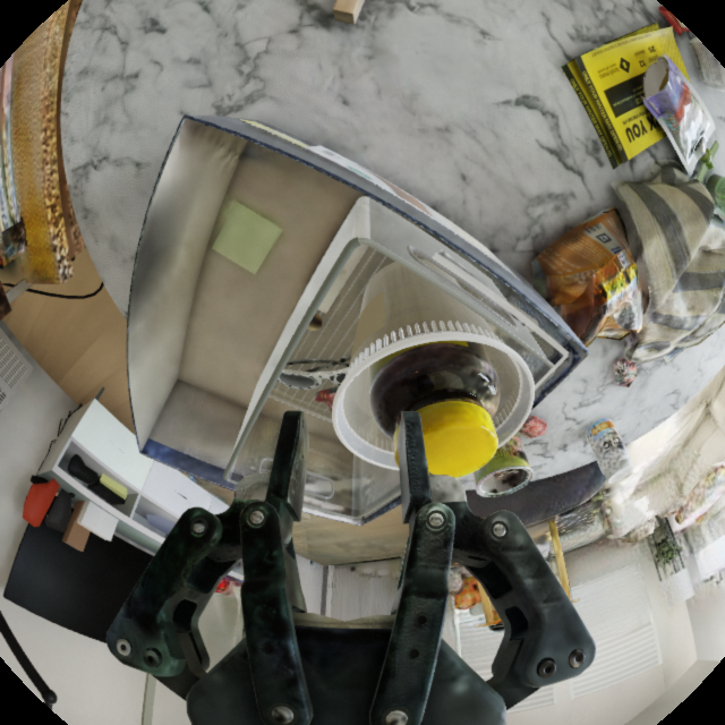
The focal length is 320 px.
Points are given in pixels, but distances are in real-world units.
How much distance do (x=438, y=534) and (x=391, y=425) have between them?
10.3cm

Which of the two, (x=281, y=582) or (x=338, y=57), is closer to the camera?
(x=281, y=582)

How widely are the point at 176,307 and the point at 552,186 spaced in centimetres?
34.1

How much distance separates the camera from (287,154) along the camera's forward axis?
0.113 metres

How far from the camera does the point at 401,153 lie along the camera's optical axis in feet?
0.674

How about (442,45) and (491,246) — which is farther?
(491,246)

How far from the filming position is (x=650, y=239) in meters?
0.175

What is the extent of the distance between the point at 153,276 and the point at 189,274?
0.073 meters

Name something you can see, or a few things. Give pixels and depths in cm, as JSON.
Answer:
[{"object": "yellow black flat packet", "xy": [596, 120], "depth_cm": 16.3}, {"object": "yellow flat package", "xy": [628, 129], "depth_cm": 15.6}, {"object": "open rectangular box", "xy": [177, 386], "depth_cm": 34.7}, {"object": "orange snack bag", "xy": [591, 284], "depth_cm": 20.1}]

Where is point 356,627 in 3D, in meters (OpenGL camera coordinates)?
(-0.002, -0.067, -0.062)

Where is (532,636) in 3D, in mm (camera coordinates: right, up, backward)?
(45, -72, -55)

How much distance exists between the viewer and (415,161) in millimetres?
209

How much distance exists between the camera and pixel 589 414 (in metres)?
0.398

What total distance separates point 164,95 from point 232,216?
0.130m

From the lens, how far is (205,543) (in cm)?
7.5

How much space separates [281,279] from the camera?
0.896 ft

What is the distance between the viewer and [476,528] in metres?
0.084
